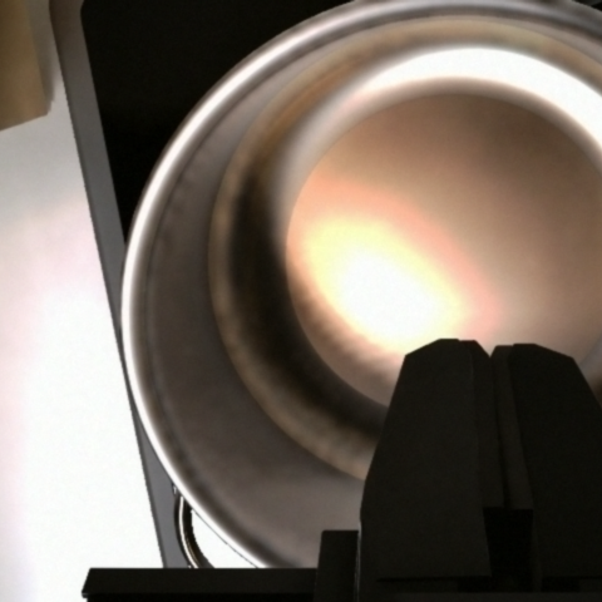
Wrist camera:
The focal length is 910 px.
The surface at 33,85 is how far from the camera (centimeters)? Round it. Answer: Depth: 20 centimetres.
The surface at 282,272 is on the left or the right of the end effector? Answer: The answer is left.
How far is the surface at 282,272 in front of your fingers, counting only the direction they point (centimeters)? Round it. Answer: About 7 centimetres along the axis.
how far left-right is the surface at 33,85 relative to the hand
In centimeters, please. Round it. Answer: For the surface at 33,85: 10 centimetres left.
